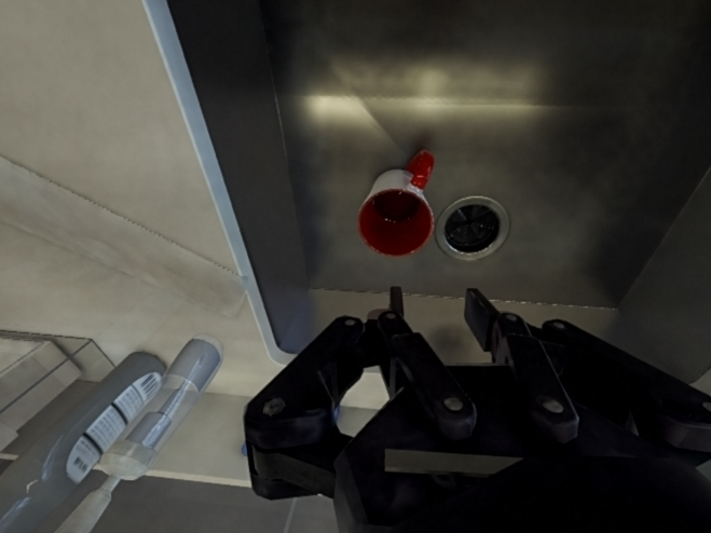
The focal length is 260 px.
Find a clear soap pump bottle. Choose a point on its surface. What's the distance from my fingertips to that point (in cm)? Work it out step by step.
Where the fingertips would meet: pixel (434, 302), depth ~ 17.0 cm
Clear soap pump bottle: pixel (161, 411), depth ~ 27.4 cm
Forward = object depth - fingertip depth = 27.4 - 17.0 = 10.4 cm
Right of the fingertips ~ -26.5 cm
Down from the fingertips ~ 13.5 cm
Total distance = sqrt(forward**2 + right**2 + down**2) = sqrt(10.4**2 + (-26.5)**2 + 13.5**2) = 31.5 cm
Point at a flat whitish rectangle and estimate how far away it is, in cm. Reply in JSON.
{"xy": [96, 224], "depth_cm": 25.9}
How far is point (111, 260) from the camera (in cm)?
28.3
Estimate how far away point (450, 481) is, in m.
0.06
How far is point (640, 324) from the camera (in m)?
0.43
